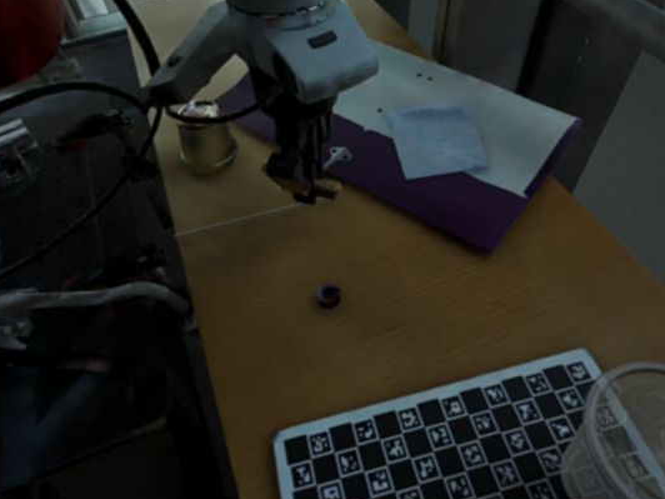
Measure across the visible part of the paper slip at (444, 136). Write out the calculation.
Physical size ≈ 11.6 cm
Endpoints: (395, 145), (478, 131)
Apparent size = √((478 − 395)² + (145 − 131)²) = 84 px
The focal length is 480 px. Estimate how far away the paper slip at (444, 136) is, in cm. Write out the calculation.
Distance from the camera = focal length × physical size / apparent size = 480 × 11.6 / 84 = 66.3 cm
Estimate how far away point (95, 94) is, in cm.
76.4
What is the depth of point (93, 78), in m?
0.794
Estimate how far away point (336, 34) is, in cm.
34.2
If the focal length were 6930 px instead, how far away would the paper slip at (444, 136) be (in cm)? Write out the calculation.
Distance from the camera = focal length × physical size / apparent size = 6930 × 11.6 / 84 = 957.0 cm
